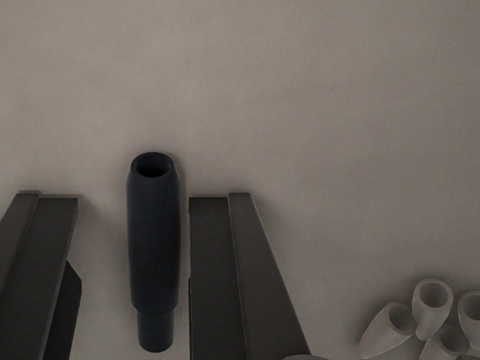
Tell me how much farther the gripper must advance to line up with the point at (470, 332).
Close to 0.6 cm.
Give me the side offset to the point at (478, 330), measured from the fingertips.
It's 7.2 cm right.
up or down in the cam view to aim at the point at (424, 281)
Should be down.
